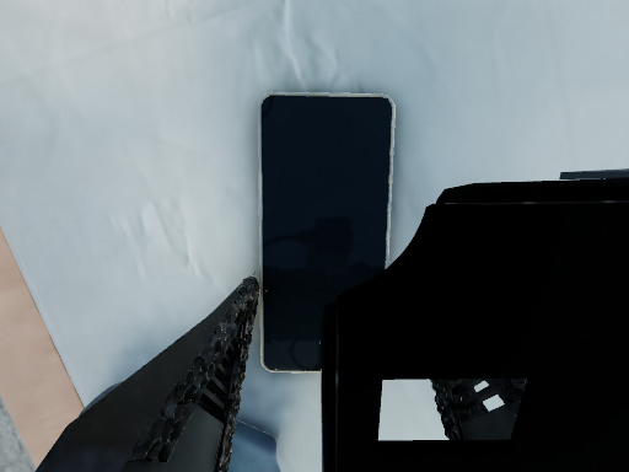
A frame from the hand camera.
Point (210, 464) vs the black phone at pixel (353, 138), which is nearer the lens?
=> Point (210, 464)
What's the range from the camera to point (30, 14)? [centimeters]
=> 11.7 cm
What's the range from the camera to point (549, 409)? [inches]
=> 0.7 in
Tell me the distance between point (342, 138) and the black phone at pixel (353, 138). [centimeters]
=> 0.6 cm
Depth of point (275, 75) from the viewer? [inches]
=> 4.8 in
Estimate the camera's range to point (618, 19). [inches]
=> 4.7 in
